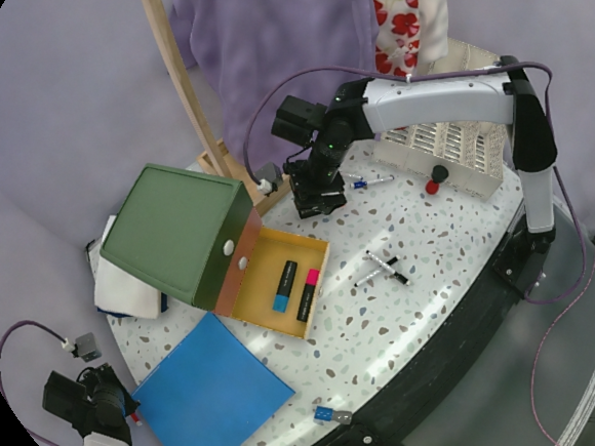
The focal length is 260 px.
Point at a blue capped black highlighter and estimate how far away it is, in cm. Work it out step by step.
Pixel: (282, 290)
Endpoints: (282, 296), (292, 260)
Apparent span = sqrt((292 - 282)^2 + (296 - 260)^2) = 37 px
True span ≈ 7.3 cm
Distance = focal length * true span / apparent span = 260 * 7.3 / 37 = 51.3 cm
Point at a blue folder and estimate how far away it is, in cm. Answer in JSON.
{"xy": [211, 407], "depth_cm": 34.8}
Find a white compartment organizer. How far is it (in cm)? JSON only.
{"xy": [397, 154], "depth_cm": 59.7}
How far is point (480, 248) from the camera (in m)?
0.530
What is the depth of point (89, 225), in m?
0.509
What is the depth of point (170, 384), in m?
0.367
